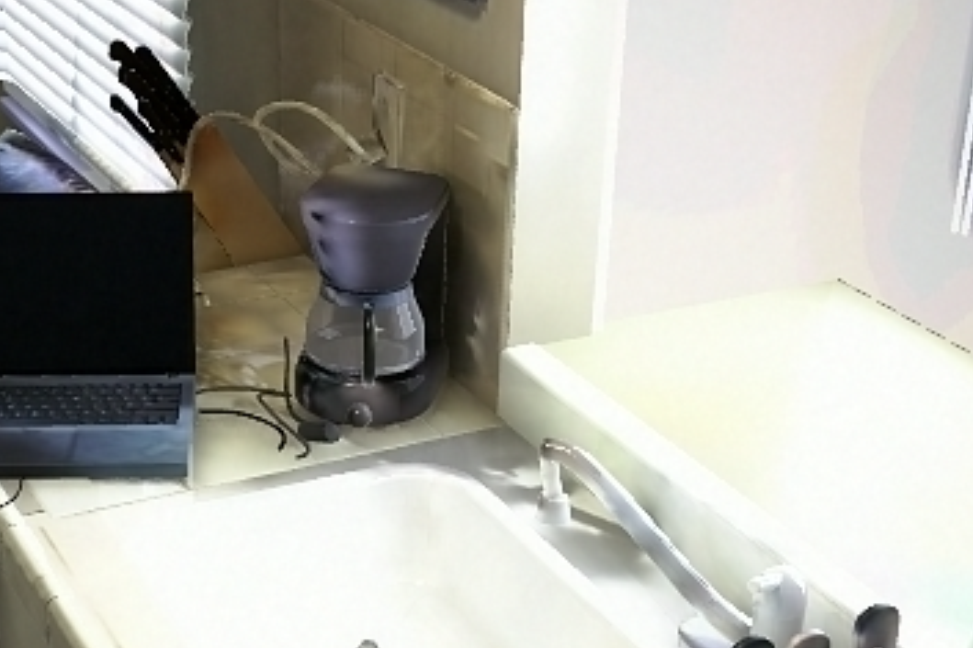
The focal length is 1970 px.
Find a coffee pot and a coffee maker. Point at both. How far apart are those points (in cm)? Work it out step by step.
Coffee pot: at (390, 332), depth ≈ 220.7 cm
Coffee maker: at (379, 244), depth ≈ 214.9 cm
Gap in the image plane ≈ 9.3 cm
Depth gap = 220.7 − 214.9 = 5.8 cm
Straight-line distance = √(gap in the image plane² + depth gap²) = √(9.3² + 5.8²) = 11.0 cm
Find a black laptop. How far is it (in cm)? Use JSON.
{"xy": [100, 354], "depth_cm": 230.5}
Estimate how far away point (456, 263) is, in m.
2.30
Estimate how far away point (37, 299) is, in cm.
229.8
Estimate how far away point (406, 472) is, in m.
2.15
